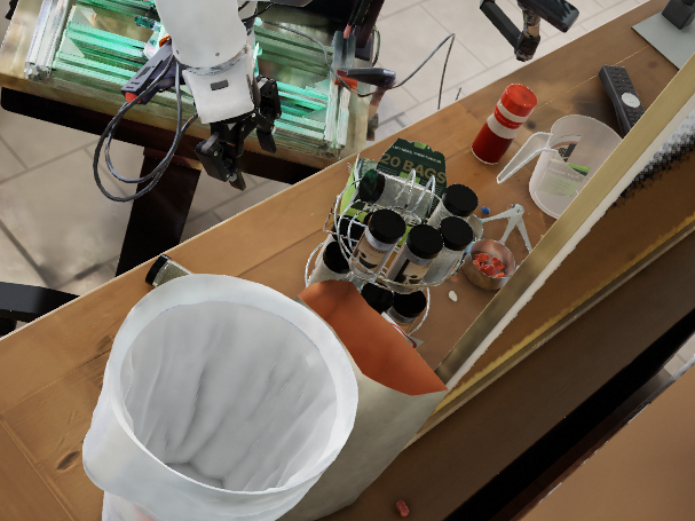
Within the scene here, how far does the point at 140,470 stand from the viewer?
103.0 centimetres

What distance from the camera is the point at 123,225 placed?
2.688 m

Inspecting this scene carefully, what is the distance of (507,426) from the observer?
61.42 inches

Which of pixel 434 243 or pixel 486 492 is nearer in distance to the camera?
pixel 434 243

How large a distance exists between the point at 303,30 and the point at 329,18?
60mm

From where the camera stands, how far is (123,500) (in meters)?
1.142

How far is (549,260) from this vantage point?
1.059 m

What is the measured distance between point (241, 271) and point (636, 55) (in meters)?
0.970

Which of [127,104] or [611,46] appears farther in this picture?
[611,46]

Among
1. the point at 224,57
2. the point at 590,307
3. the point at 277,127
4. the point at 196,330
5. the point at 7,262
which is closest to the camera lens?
the point at 196,330

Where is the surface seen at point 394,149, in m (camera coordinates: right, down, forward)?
(0.064, -0.152, 1.597)

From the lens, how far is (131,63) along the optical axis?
1884 millimetres

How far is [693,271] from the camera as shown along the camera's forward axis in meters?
1.850

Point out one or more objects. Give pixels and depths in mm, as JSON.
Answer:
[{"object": "remote control", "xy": [608, 78], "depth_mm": 2044}, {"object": "white bin", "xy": [243, 424], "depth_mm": 1293}]

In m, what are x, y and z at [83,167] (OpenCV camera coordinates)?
(-0.627, -0.220, 2.753)

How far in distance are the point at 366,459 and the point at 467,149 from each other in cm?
71.0

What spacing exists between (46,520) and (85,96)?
0.773 metres

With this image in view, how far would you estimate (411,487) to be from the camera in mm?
1459
